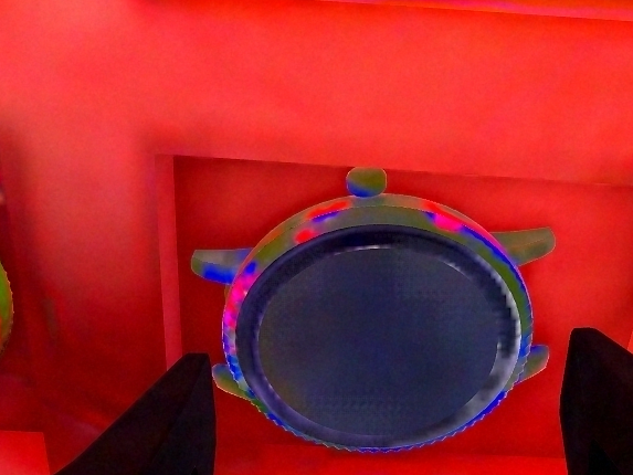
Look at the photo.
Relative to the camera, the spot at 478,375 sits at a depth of 0.132 m.
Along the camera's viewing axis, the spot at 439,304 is 0.126 m out.
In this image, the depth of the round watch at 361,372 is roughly 0.132 m.
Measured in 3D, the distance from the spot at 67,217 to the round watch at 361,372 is 0.045 m.
